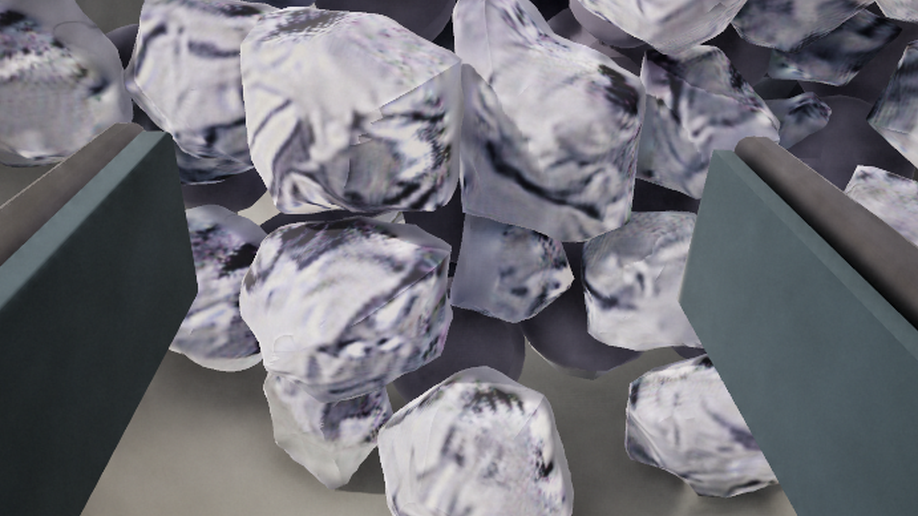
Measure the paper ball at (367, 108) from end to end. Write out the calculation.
Real span ≈ 3.9 cm
Edge pixels: (245, 111), (463, 107)
Span in the image = √((463 - 245)² + (111 - 107)²) = 218 px
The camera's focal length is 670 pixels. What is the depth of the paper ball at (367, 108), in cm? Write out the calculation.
Depth = focal length × real span / span in the image = 670 × 3.9 / 218 = 12.0 cm
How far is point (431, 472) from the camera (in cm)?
12.5
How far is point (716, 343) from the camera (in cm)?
7.3
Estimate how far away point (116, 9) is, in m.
0.200
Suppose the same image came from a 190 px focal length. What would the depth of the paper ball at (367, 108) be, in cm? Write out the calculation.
Depth = focal length × real span / span in the image = 190 × 3.9 / 218 = 3.4 cm
